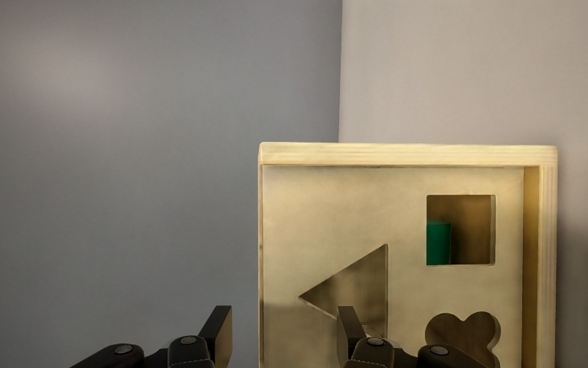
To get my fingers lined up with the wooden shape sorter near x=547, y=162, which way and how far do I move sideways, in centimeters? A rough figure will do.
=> Looks like 12 cm right.
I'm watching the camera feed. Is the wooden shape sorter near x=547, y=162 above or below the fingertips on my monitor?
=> The wooden shape sorter near x=547, y=162 appears above the fingertips in the shot.
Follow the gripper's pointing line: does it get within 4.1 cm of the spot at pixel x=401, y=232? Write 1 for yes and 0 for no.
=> 0
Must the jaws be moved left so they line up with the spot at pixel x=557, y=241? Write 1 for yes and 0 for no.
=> 0
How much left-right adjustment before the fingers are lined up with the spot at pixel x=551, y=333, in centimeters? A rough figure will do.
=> Just about 13 cm right.
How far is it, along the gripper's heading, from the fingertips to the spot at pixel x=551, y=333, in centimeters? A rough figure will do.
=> Around 1 cm forward.
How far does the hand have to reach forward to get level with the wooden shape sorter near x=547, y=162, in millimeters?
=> Still 7 mm.
